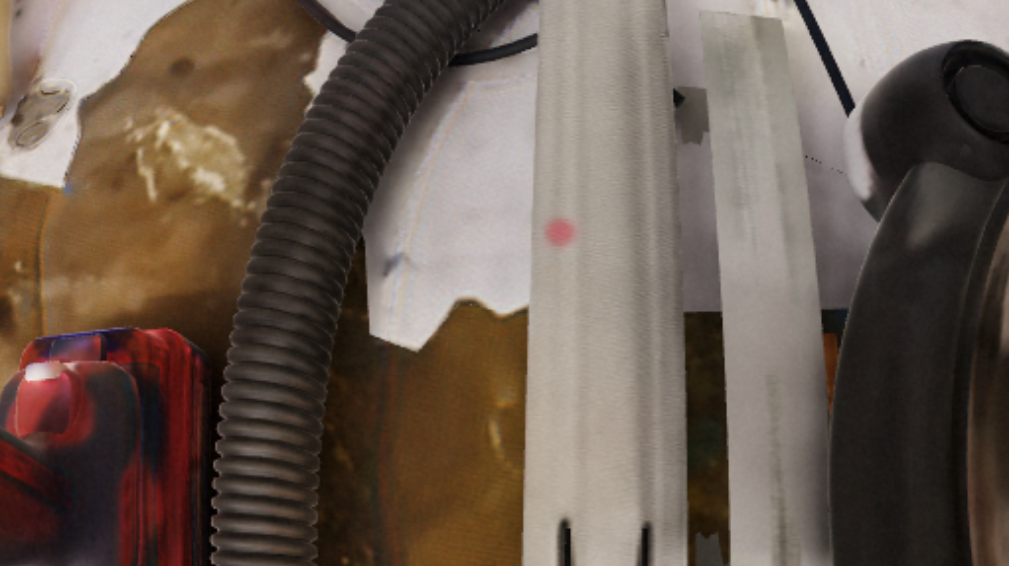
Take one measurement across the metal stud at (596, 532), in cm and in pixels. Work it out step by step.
Physical size ≈ 5.0 cm
Opposite edges: (523, 532), (687, 534)
Size in the image = √((687 - 523)² + (534 - 532)²) = 164 px
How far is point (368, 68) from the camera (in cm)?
28.8
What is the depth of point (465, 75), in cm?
33.2
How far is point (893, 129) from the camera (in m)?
0.252
